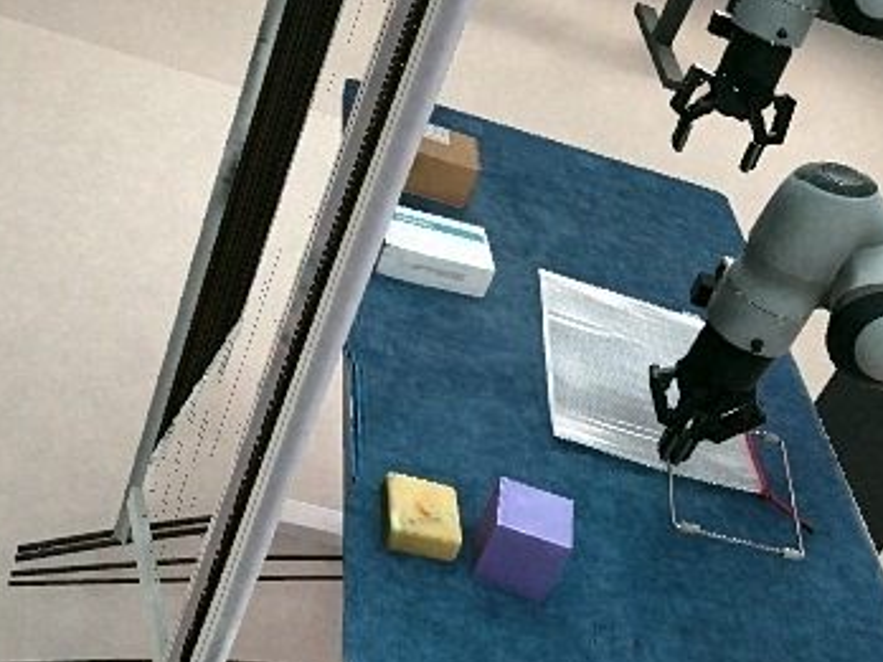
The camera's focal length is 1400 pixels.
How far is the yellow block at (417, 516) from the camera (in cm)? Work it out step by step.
Actual size ≈ 7.3 cm
Edges: (381, 509), (458, 524)
Apparent size = sqrt((458 - 381)^2 + (524 - 509)^2) = 78 px
Depth = focal length * actual size / apparent size = 1400 * 7.3 / 78 = 131.0 cm
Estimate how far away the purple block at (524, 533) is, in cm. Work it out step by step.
Actual size ≈ 9.8 cm
Edges: (505, 590), (540, 489)
Apparent size = sqrt((540 - 505)^2 + (590 - 489)^2) = 107 px
Depth = focal length * actual size / apparent size = 1400 * 9.8 / 107 = 128.2 cm
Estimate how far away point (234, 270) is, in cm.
222.1
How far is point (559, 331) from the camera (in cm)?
165.5
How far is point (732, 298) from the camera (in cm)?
129.8
